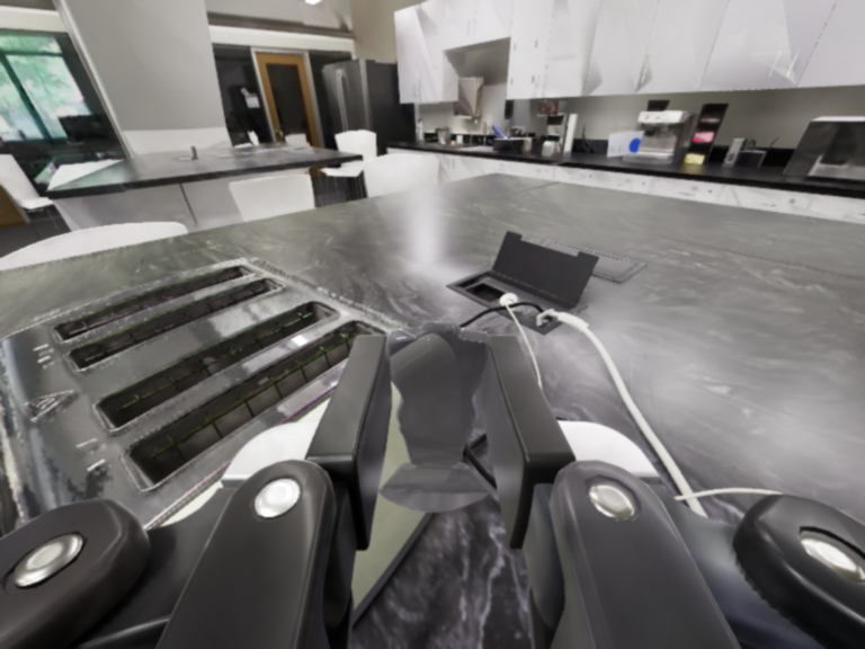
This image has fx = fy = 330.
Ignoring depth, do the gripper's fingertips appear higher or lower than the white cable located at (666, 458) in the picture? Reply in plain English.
The gripper's fingertips are higher in the picture.

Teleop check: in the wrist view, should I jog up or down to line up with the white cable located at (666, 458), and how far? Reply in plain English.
Go 21 cm down.

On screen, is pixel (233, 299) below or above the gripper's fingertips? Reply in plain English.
In the 2D image, pixel (233, 299) is above the gripper's fingertips.

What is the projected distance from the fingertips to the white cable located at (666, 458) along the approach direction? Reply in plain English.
Something like 16 cm.

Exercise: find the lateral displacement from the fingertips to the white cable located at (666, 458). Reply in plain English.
About 22 cm to the right, I think.

